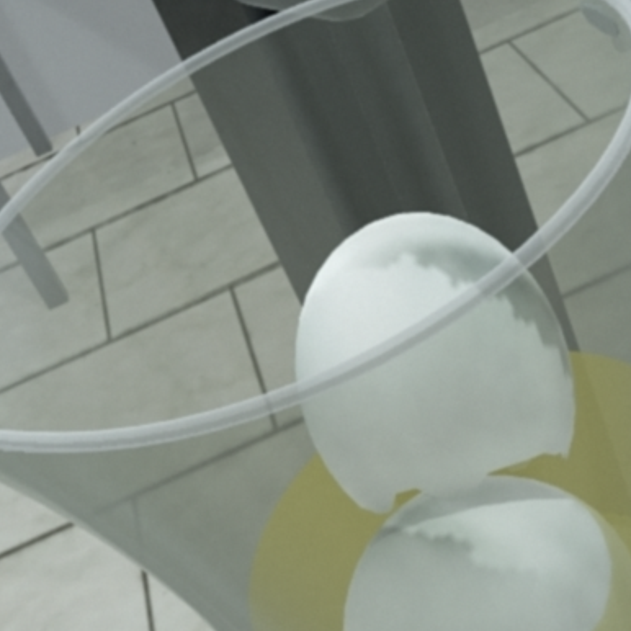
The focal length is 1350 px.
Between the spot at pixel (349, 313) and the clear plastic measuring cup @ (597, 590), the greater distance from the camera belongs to the spot at pixel (349, 313).
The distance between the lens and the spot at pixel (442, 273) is 19.4 cm.
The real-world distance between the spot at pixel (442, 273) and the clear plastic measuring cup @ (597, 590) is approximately 5.3 cm.
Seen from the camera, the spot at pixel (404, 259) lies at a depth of 19.6 cm.
